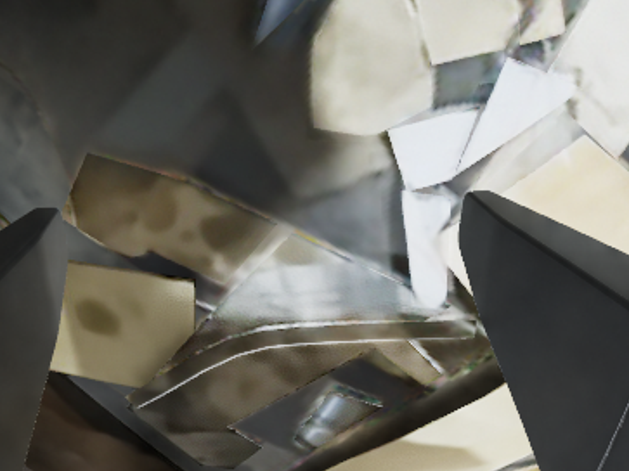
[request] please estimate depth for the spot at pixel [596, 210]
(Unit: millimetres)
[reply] About 239 mm
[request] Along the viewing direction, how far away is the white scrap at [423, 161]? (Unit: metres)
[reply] About 0.233 m
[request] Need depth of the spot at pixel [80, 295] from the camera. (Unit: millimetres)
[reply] About 287 mm
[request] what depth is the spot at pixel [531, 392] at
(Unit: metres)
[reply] About 0.095 m
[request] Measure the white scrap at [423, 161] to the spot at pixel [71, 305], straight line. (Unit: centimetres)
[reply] About 16.6 cm
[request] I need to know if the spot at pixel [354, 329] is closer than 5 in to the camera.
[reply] No
